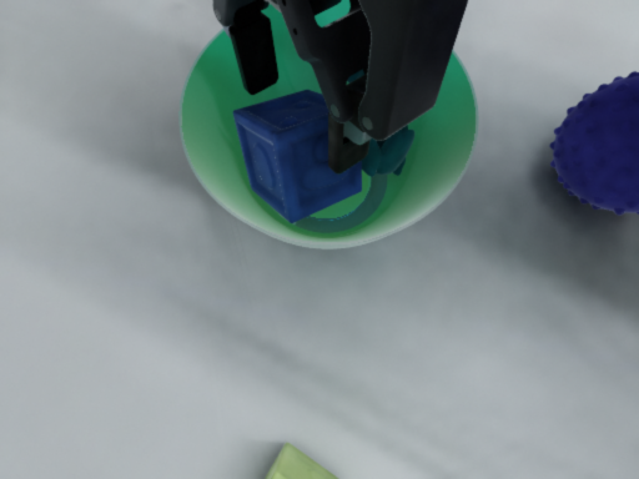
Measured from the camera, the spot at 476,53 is 29.1 centimetres away.
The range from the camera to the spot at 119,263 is 23.5 centimetres.
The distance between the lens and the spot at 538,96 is 27.8 centimetres.
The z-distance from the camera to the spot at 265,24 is 18.1 centimetres.
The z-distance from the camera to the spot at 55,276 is 23.2 centimetres.
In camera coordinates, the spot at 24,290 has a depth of 22.9 centimetres.
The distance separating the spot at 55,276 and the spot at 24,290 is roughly 2.1 centimetres.
